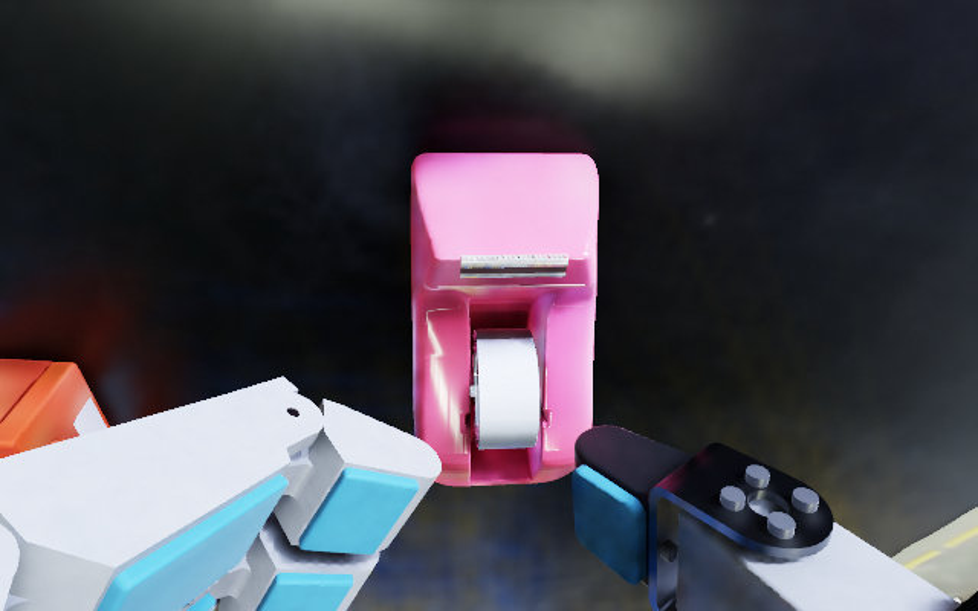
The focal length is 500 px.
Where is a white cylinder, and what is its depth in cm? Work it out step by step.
Pixel: (501, 361)
Opposite edges: (505, 328), (505, 448)
Span in the image = 448 − 328 = 120 px
Physical span ≈ 3.4 cm
Distance from the camera = focal length × physical span / span in the image = 500 × 3.4 / 120 = 14.2 cm
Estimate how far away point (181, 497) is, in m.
0.073
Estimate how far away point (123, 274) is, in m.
0.151
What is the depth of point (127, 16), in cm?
10.8
